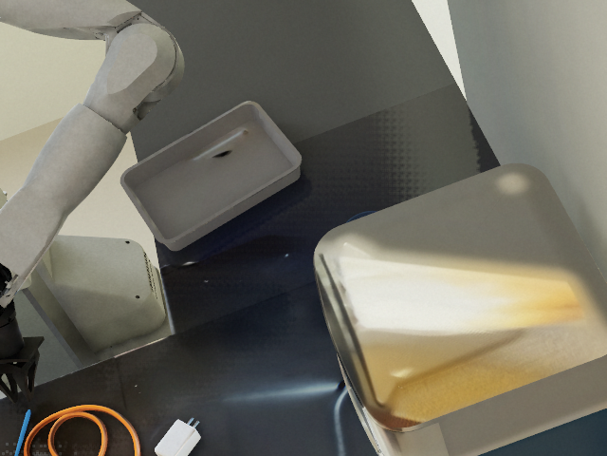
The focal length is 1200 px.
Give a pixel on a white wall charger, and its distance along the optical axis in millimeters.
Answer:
(183, 442), 1854 millimeters

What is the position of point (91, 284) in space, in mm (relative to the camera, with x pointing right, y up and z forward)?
(-507, -135, 2860)

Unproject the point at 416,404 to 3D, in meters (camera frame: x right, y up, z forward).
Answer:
(0.133, -0.206, 1.404)

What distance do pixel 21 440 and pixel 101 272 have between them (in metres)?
0.973

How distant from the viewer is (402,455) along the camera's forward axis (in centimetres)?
144.8

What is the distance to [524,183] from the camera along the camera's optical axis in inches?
61.54

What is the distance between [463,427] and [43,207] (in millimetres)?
777

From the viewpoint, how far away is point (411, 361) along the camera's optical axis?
1.432 meters

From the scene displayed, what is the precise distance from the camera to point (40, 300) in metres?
2.592

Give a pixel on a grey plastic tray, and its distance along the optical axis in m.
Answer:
[228,151], 2.254 m

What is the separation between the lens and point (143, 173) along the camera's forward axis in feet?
7.375

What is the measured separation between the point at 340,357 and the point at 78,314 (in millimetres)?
1507

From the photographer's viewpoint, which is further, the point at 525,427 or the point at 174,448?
the point at 174,448

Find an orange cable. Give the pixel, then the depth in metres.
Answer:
[80,412], 1.956 metres

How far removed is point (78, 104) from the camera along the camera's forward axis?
1879mm

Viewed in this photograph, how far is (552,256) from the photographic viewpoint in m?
1.477

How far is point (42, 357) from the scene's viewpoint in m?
2.693

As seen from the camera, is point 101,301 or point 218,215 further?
point 101,301

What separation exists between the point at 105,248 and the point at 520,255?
1653 millimetres

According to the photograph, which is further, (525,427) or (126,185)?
(126,185)
